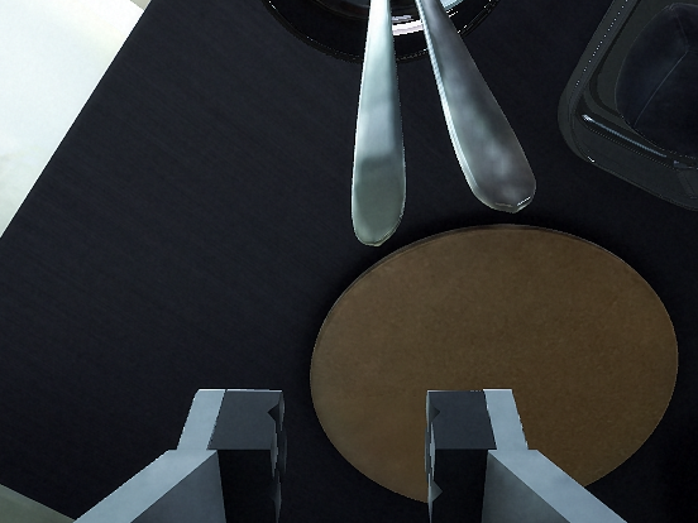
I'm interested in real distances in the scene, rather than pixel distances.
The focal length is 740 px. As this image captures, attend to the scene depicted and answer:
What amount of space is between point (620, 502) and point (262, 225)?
0.871 feet

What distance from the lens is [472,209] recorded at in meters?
0.33

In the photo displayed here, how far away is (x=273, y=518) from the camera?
4.82 inches

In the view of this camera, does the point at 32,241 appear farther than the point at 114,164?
Yes

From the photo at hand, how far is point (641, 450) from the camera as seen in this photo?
0.41 m

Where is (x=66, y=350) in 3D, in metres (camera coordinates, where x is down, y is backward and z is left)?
(0.046, -0.387, 0.145)

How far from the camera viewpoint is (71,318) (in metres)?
0.38

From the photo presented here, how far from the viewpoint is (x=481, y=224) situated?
0.34m

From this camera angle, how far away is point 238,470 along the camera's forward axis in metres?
0.12

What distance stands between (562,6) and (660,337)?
0.17m

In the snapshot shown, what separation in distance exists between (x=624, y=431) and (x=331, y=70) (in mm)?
240

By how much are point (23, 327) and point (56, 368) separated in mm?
28

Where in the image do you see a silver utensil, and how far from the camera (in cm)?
(481, 114), 16.4 cm

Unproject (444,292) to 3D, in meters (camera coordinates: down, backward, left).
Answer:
(0.014, -0.345, -0.044)

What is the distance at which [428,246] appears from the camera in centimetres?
33.3

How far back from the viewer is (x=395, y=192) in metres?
0.17

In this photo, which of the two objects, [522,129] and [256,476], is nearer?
[256,476]

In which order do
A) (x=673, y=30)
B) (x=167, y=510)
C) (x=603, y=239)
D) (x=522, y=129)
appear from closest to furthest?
(x=167, y=510), (x=673, y=30), (x=522, y=129), (x=603, y=239)
